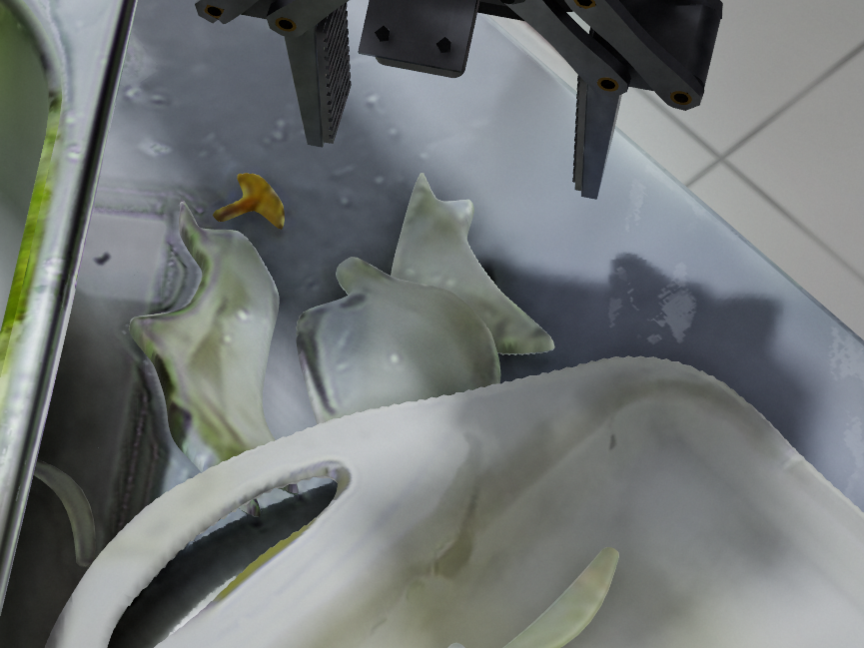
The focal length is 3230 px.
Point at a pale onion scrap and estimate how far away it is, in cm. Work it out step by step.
Position in the image: (440, 348)
Edge pixels: (301, 371), (481, 266)
Size in pixels = √((481 - 301)² + (371 - 266)²) = 208 px
True size ≈ 6.5 cm
Distance = focal length · true size / size in pixels = 3230 · 6.5 / 208 = 100.9 cm
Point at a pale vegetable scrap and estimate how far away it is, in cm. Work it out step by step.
Position in the image: (208, 376)
Edge pixels: (145, 354), (279, 299)
Size in pixels = √((279 - 145)² + (354 - 299)²) = 145 px
True size ≈ 4.3 cm
Distance = focal length · true size / size in pixels = 3230 · 4.3 / 145 = 95.8 cm
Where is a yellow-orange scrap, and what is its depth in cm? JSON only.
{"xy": [261, 195], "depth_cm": 98.0}
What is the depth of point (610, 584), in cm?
90.1
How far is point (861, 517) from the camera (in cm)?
89.9
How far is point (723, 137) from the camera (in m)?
2.130
